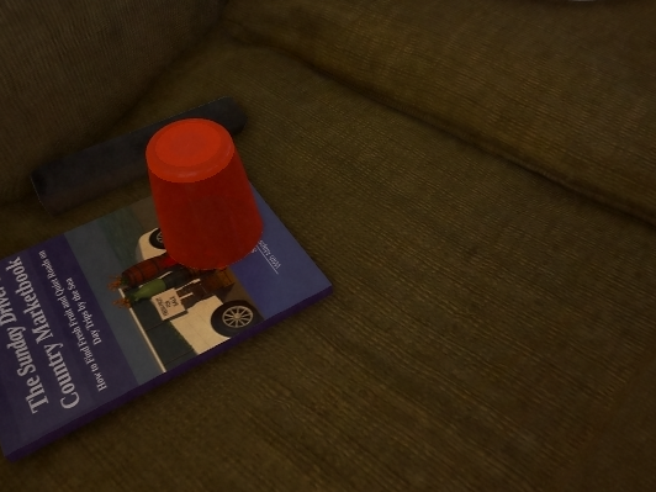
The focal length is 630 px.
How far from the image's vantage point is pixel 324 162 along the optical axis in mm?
532

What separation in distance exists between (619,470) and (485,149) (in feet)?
0.969

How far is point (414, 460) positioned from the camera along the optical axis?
13.97 inches

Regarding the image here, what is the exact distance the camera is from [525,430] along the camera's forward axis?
361mm

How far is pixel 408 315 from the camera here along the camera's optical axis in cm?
42.8

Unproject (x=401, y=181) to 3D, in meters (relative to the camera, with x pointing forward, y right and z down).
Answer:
(0.515, 0.060, -0.052)

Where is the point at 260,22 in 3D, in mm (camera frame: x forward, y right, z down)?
(673, -69, -231)

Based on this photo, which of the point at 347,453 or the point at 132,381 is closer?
the point at 347,453

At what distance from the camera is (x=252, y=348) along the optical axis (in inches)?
16.63

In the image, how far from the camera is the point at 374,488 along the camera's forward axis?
1.140 ft

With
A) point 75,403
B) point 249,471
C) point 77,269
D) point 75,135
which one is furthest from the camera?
point 75,135

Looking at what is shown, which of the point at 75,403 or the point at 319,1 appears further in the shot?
the point at 319,1

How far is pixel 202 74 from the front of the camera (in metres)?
0.610

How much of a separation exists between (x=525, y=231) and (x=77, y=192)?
13.96 inches

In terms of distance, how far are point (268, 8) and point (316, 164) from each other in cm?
23.8

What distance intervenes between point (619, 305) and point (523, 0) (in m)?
0.359

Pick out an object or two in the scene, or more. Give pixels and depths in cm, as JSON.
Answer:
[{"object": "red cup", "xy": [228, 226], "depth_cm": 43.4}, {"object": "purple book", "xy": [83, 307], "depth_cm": 43.8}]

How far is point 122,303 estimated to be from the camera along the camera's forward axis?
43.8 centimetres
